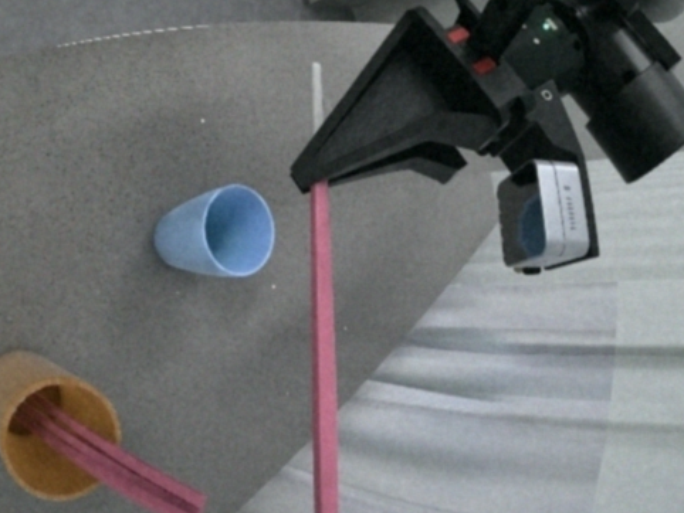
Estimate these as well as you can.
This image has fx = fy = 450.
is the stick near (324, 430) further away than 8 cm from cam
yes
How far back from the lens is the blue cup near (239, 220)?
~41.9 cm
Say the depth of the surface at (407, 23).
~16.4 cm
How far is the surface at (561, 126) from where the picture was taken?
~17.6 cm
